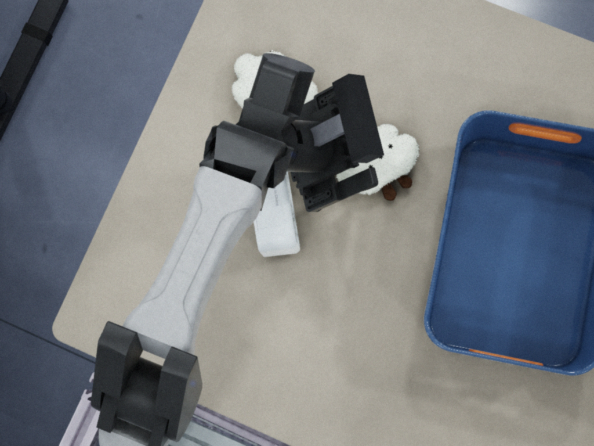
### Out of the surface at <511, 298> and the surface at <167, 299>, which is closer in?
The surface at <167, 299>

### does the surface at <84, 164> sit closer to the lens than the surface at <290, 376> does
No

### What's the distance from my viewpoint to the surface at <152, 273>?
135 cm

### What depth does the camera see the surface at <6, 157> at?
233 cm

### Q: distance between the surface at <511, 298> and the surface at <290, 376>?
28 cm

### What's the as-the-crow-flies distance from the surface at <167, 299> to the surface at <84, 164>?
136 cm

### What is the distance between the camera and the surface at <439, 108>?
136 cm

